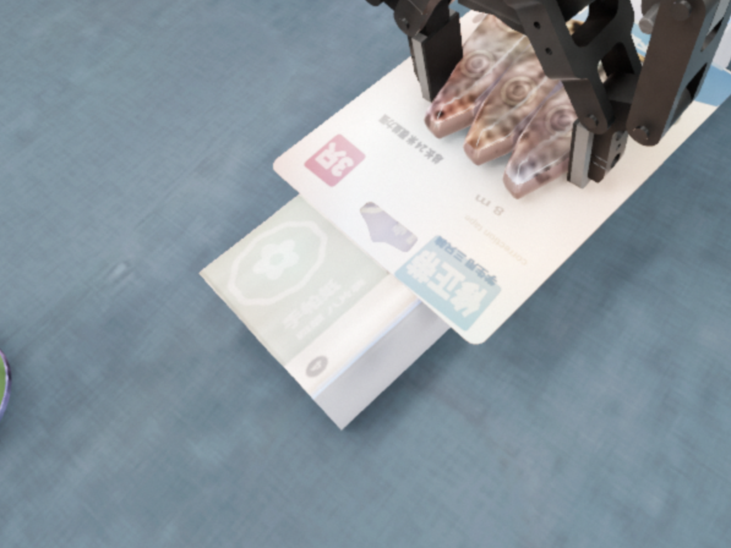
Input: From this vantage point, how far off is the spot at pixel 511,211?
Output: 23.9 centimeters
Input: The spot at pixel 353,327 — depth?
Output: 23.3 centimeters
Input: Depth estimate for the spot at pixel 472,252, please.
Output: 23.5 centimeters
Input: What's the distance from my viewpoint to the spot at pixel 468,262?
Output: 23.3 centimeters
